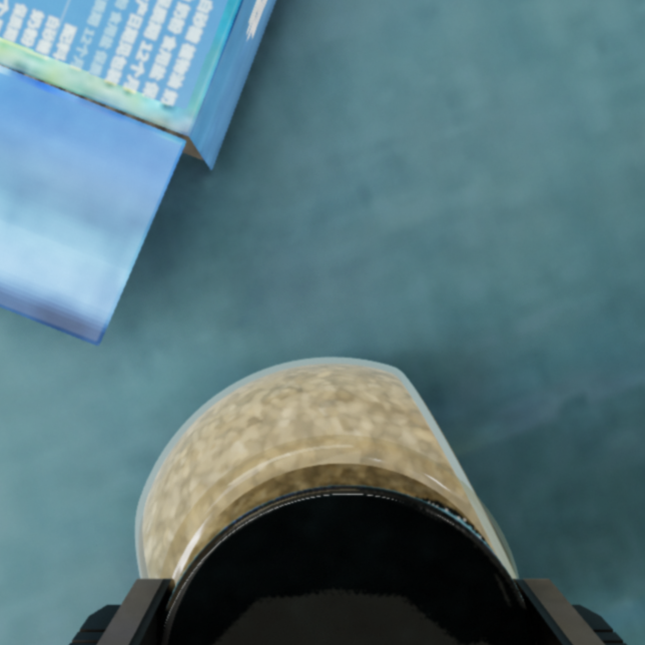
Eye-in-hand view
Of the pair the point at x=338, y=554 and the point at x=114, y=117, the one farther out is the point at x=114, y=117.
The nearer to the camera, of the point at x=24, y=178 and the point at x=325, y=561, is the point at x=325, y=561.
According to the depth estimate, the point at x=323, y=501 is 0.13 metres from the camera.
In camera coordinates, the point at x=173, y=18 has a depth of 0.18 metres.
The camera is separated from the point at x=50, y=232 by 0.18 metres.
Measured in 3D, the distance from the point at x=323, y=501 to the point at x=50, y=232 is 0.10 metres.
